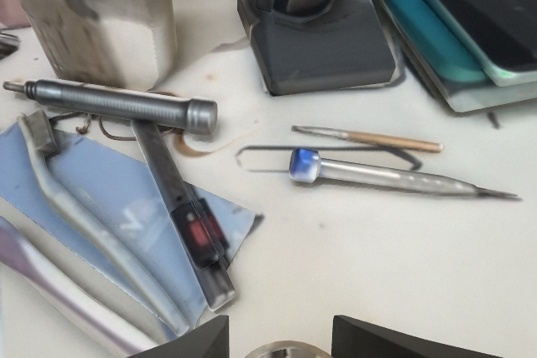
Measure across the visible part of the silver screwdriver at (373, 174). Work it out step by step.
True size ≈ 12.3 cm
Endpoints: (289, 163), (517, 195)
Size in the image = √((517 - 289)² + (195 - 163)²) = 230 px
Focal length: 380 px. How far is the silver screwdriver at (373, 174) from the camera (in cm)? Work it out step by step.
Distance = focal length · true size / size in the image = 380 · 12.3 / 230 = 20.3 cm
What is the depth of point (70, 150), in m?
0.210
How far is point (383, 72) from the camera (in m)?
0.244
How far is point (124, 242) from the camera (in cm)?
17.9
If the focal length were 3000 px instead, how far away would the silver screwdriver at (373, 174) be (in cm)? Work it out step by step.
Distance = focal length · true size / size in the image = 3000 · 12.3 / 230 = 160.4 cm
